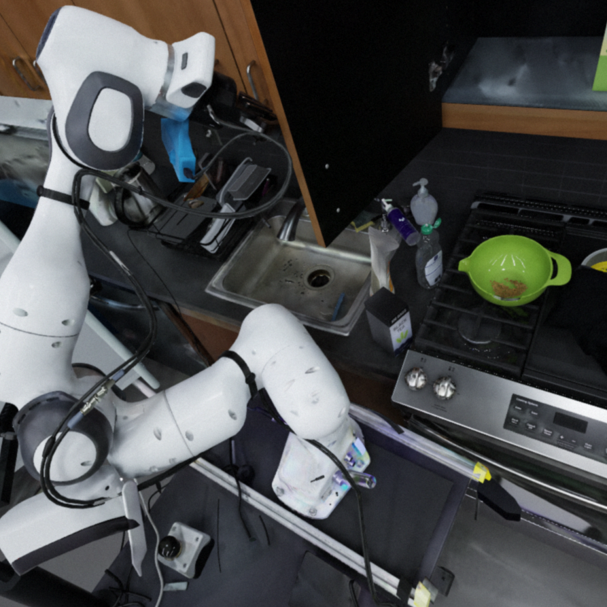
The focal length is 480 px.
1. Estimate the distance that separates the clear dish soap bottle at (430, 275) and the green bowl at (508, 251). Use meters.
0.22 m
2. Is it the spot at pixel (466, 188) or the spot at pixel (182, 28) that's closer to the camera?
the spot at pixel (182, 28)
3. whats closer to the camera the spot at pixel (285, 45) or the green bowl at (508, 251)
the spot at pixel (285, 45)
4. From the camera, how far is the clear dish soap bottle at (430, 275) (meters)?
1.33 m
